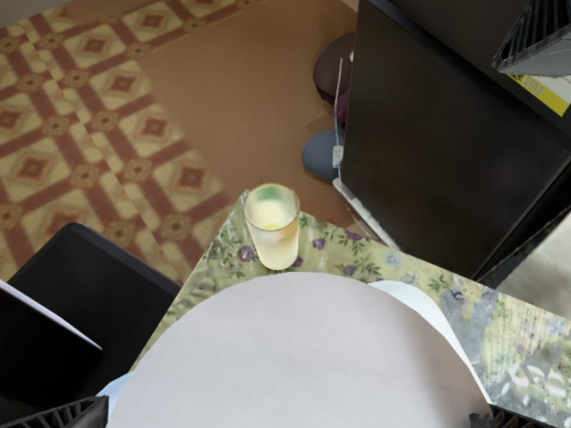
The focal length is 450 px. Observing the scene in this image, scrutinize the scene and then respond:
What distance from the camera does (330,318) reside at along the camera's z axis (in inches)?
4.78

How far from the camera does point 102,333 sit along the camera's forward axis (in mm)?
1050

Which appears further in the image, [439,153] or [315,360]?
[439,153]

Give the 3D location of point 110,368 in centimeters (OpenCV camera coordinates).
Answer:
(-37.9, 33.7, 100.9)

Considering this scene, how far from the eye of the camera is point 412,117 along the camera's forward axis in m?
0.972

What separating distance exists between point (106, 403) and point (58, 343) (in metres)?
0.853

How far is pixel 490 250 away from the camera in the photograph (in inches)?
39.17

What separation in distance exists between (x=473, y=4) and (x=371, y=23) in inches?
10.62

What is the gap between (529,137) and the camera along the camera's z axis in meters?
0.728

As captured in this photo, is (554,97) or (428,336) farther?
(554,97)

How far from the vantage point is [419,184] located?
1.089 meters

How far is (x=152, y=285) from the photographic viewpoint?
3.613 ft

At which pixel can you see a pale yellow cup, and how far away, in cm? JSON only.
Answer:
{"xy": [270, 203], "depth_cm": 58.3}

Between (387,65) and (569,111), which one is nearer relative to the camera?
(569,111)

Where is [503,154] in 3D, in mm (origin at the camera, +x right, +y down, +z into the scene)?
(399, -108, 798)

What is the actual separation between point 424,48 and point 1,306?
2.731 ft

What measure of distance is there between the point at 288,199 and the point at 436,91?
47.2cm

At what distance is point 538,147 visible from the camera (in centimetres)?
72.3
